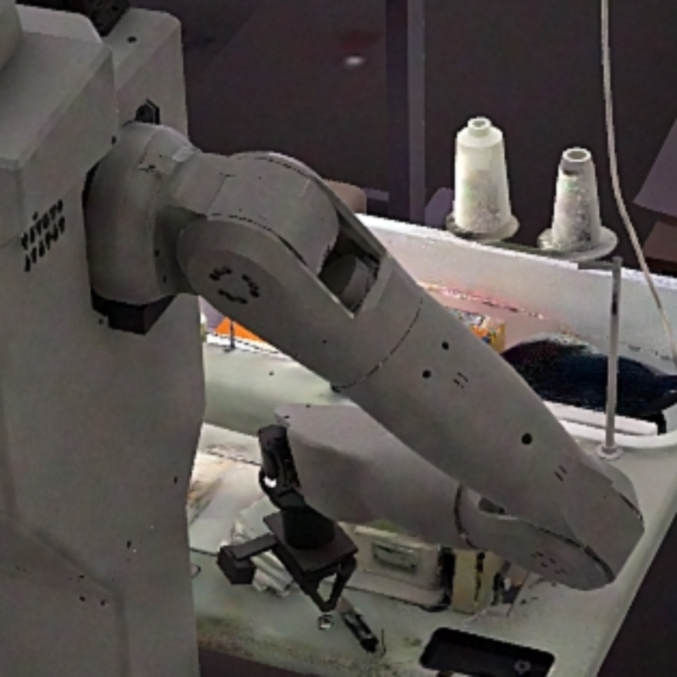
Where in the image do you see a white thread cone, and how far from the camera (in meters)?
[574, 190], 2.987 meters

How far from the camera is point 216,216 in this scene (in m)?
2.219

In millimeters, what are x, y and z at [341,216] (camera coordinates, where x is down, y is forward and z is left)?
(-103, 2276, -3)

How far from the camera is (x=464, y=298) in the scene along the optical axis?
3.625 metres

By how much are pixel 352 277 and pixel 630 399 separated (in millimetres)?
1161

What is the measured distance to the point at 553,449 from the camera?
2349 millimetres

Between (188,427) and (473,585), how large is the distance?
531 millimetres

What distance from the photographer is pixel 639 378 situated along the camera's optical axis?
3.411m

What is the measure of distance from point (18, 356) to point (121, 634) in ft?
1.394

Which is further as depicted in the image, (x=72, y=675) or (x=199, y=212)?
(x=72, y=675)

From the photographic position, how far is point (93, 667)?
99.78 inches

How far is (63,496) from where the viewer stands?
230.6 cm

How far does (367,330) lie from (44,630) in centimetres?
49.8

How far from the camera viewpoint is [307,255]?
2.231m

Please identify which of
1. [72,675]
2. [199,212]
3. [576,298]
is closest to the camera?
[199,212]

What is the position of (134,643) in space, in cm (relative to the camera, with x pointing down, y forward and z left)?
(28.9, 252.4, 19.3)

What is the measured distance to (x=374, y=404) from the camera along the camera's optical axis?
2.305 meters
